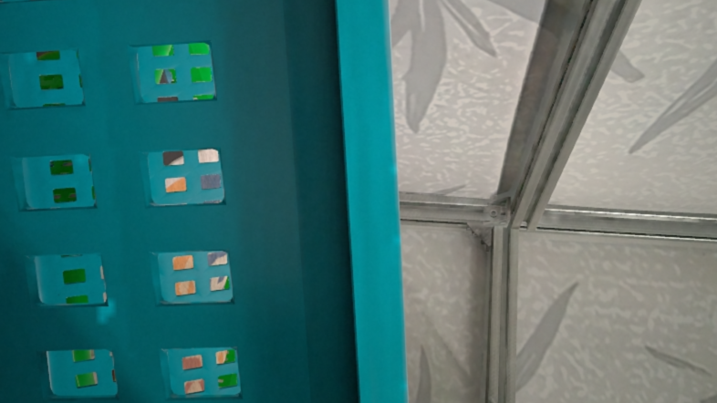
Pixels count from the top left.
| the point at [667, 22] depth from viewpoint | 61.3 centimeters |
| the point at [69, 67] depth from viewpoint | 28.3 centimeters |
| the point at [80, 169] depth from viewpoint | 28.9 centimeters |
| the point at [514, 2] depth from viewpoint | 61.1 centimeters |
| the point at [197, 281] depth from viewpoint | 31.0 centimeters |
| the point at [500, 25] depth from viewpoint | 64.0 centimeters |
